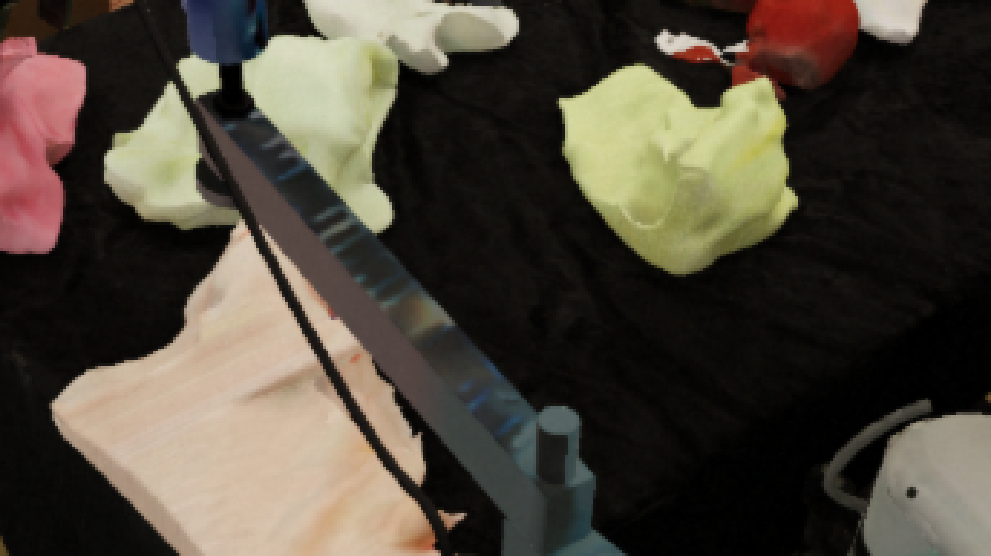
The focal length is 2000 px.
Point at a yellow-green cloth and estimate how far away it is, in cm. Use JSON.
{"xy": [715, 171], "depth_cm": 127.1}
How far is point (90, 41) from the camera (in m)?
1.482
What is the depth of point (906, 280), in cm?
130.9
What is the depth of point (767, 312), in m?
1.285
